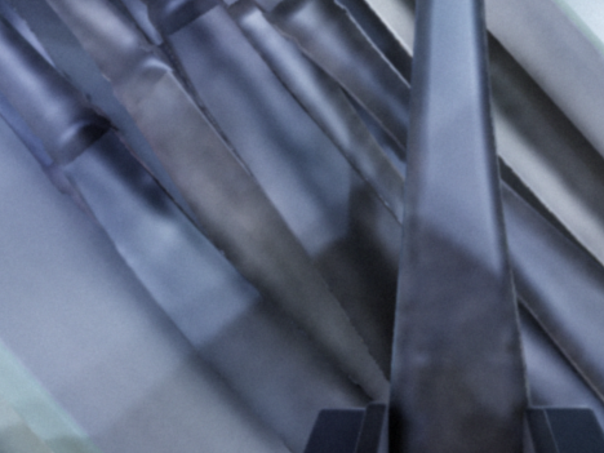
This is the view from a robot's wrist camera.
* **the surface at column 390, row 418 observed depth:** 8.3cm.
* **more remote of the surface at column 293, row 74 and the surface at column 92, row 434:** The surface at column 293, row 74.
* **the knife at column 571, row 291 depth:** 13.9cm.
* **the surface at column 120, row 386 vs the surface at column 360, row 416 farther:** The surface at column 120, row 386.
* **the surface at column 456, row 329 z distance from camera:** 7.9cm.
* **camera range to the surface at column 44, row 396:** 12.5cm.
